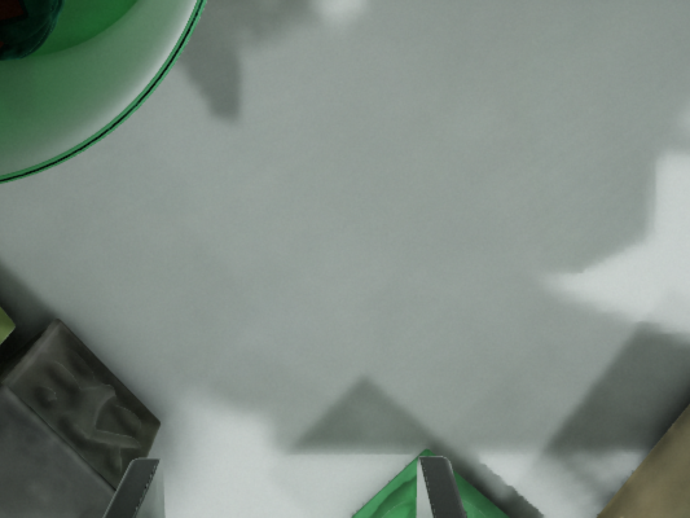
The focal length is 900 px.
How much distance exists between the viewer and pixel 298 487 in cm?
33.9

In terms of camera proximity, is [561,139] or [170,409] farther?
[170,409]

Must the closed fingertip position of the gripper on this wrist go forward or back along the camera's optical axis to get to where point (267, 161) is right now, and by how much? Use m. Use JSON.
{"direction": "forward", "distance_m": 0.095}

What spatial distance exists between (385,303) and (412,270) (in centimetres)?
1.5

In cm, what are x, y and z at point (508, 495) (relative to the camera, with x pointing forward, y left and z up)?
(34.0, -6.1, -8.9)

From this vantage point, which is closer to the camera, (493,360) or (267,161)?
(267,161)

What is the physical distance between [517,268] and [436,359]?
1.70 inches

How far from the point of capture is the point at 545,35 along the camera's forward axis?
0.287m

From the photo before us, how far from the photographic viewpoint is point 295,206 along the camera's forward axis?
1.001ft

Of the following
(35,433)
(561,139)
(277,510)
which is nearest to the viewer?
(35,433)

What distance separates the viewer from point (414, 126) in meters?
0.296

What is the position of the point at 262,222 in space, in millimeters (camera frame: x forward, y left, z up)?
(307, 28, 13)

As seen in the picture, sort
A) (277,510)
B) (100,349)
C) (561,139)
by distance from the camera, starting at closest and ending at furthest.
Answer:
(561,139), (100,349), (277,510)

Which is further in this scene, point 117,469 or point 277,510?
point 277,510

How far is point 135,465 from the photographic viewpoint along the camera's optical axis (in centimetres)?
19.1

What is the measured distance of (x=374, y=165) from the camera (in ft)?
0.986

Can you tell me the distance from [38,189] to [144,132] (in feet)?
0.138

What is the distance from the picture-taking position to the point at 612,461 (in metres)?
0.335

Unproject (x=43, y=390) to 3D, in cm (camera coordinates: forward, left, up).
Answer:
(28.2, 9.5, -4.1)

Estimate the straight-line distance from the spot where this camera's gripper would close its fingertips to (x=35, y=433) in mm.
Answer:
107

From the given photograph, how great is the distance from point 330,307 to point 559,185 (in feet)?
0.289

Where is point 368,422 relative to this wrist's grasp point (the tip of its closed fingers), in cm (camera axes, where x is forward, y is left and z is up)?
(12.6, -2.0, -0.7)

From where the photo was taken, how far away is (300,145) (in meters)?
0.299

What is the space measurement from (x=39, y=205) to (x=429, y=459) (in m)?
0.176

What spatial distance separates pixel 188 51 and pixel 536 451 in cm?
18.8

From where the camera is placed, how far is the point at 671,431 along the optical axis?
32.7 cm

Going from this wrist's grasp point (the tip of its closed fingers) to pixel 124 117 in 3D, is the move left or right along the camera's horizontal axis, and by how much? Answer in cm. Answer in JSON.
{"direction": "left", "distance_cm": 4.0}
